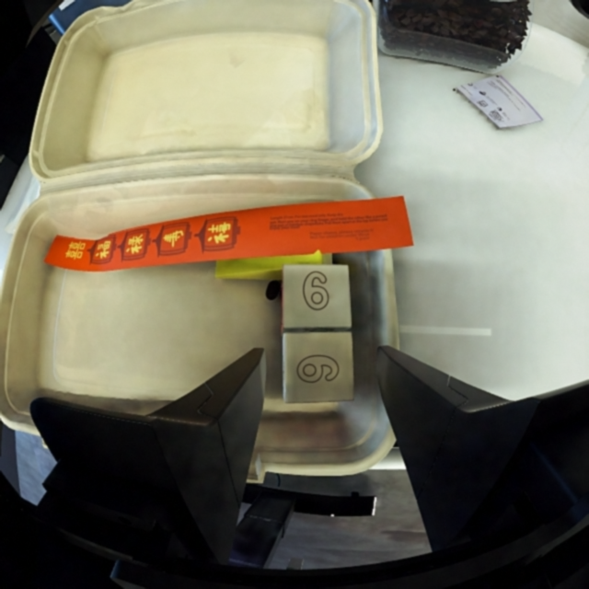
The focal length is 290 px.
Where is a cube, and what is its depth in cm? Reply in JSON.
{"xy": [304, 371], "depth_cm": 12.0}
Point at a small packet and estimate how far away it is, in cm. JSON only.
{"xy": [506, 109], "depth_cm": 17.6}
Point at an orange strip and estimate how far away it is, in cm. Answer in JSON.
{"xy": [364, 232], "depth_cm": 13.8}
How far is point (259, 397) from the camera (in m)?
0.091
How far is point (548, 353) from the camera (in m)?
0.133
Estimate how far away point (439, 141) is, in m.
0.181
